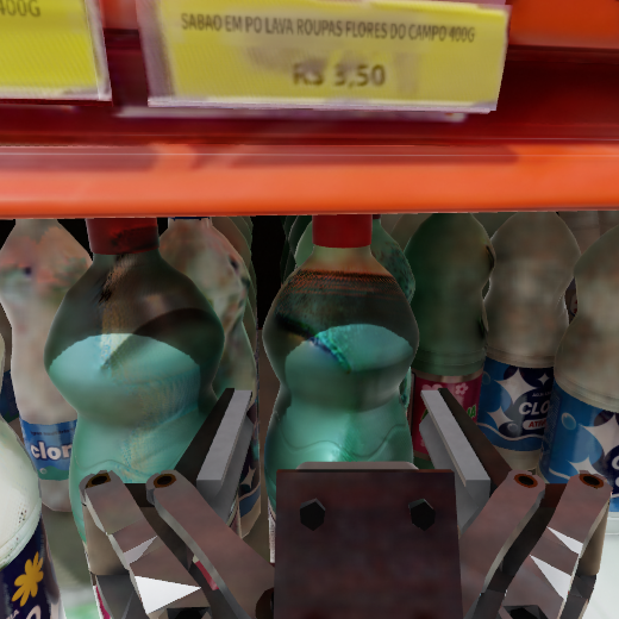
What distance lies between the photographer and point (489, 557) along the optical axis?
9.9cm

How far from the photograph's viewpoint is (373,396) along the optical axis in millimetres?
191

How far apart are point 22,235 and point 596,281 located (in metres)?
0.40

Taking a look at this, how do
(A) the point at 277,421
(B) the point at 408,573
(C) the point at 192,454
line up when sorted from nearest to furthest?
1. (B) the point at 408,573
2. (C) the point at 192,454
3. (A) the point at 277,421

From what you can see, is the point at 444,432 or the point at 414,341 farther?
the point at 414,341

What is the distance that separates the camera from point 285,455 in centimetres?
20.7

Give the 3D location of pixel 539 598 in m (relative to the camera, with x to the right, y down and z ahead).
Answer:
(0.046, 0.057, 0.090)

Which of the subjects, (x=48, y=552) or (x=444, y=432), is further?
(x=48, y=552)

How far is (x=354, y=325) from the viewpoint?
6.98 inches

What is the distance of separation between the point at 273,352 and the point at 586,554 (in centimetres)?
12.6

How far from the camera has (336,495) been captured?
6.7 cm

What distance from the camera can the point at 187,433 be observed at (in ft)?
0.64

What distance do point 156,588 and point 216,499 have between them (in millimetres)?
50

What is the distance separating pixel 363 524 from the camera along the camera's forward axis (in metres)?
0.07

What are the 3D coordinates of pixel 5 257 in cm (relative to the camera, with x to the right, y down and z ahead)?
(-20.8, -3.7, 30.3)

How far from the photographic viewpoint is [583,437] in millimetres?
321
